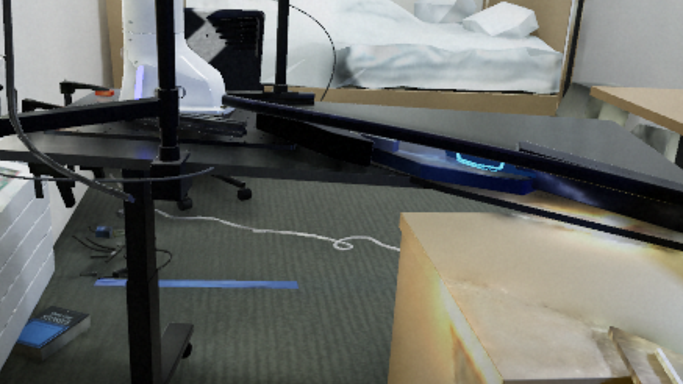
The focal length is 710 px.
Estimate depth: the book at column 39, row 345. In m, please.
1.91 m
Give me the depth of the point at column 82, row 277. In m, please.
2.39 m
Is the office chair at column 239, row 16 nearer than 4 m to the camera or not? (Y/N)
Y
